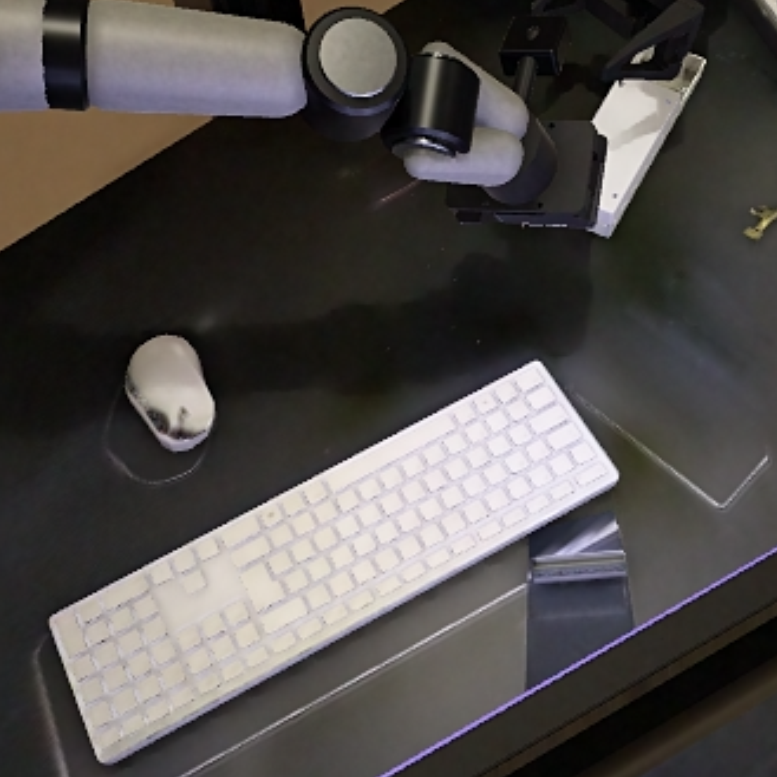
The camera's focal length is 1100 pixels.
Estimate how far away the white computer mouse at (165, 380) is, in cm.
94.0
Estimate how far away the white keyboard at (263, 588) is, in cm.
82.1
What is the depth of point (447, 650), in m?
0.810
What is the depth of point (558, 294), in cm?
93.3
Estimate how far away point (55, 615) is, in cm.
82.4
